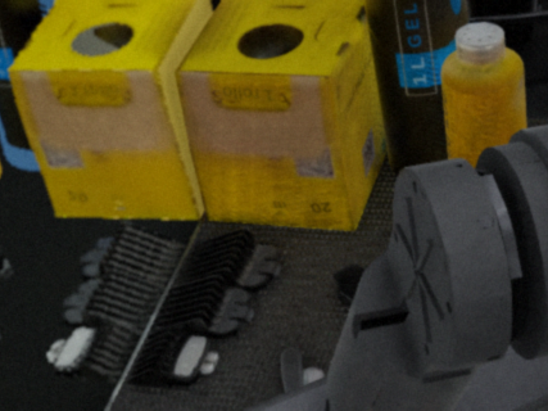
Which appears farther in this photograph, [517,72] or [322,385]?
[517,72]

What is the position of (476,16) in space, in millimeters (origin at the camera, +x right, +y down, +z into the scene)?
(165, -154, 1361)

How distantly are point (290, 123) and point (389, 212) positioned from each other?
11.4 centimetres

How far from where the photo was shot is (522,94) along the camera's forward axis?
1137 mm

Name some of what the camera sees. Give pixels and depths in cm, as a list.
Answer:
- black clipper guard (196,305): 115.1 cm

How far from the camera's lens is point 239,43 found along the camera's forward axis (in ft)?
3.92

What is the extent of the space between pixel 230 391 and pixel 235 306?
8.0 centimetres

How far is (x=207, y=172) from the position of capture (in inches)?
47.79

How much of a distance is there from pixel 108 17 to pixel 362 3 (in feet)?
0.70

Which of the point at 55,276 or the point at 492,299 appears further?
the point at 55,276

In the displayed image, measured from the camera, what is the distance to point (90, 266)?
3.477 feet

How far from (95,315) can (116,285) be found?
0.116 feet

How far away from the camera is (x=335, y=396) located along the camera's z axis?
60.2 cm

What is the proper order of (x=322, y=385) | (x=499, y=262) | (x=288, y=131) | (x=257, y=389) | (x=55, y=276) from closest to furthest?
(x=499, y=262) < (x=322, y=385) < (x=55, y=276) < (x=257, y=389) < (x=288, y=131)

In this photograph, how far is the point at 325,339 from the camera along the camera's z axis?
111.7 centimetres

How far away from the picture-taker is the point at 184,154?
1205 millimetres

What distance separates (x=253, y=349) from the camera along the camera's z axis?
3.677 feet

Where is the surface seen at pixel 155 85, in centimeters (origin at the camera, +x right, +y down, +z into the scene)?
(-8.1, -8.3, 115.0)
